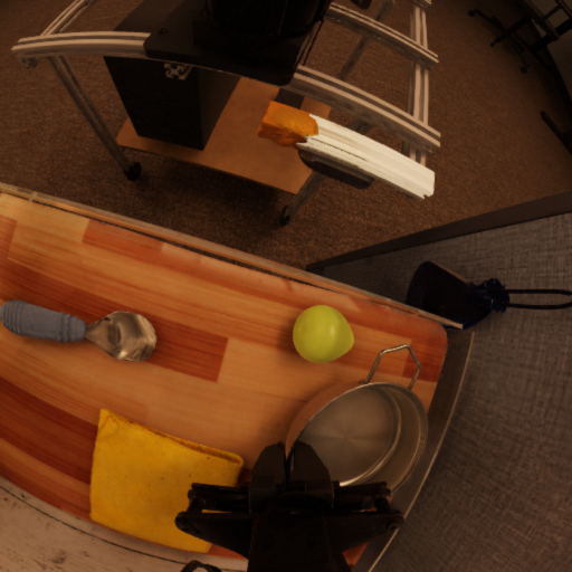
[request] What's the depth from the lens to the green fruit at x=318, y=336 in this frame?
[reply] 15.2 centimeters
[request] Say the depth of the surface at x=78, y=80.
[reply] 26.5 centimeters
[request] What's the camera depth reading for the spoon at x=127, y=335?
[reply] 15.8 centimeters
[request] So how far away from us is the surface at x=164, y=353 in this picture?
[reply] 16.4 centimeters
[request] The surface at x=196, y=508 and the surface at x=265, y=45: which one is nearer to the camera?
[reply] The surface at x=196, y=508
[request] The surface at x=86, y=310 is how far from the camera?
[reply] 15.4 centimeters
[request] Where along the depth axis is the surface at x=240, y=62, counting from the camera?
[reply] 17.1 centimeters
